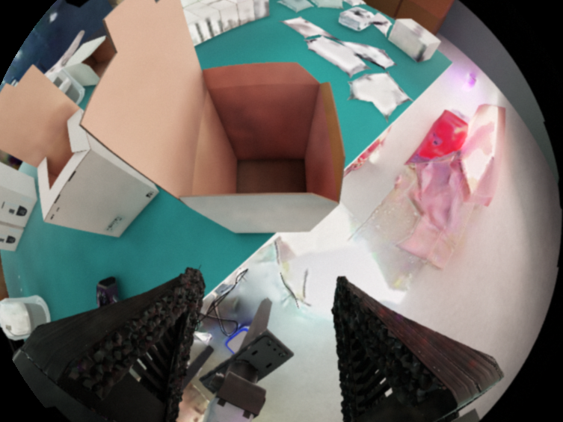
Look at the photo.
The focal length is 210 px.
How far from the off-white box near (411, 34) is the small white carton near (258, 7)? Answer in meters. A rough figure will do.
The distance is about 0.59 m.
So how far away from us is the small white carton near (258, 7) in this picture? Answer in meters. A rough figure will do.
I'd say 0.55 m.
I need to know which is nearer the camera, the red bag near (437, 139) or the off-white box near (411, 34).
The off-white box is nearer.
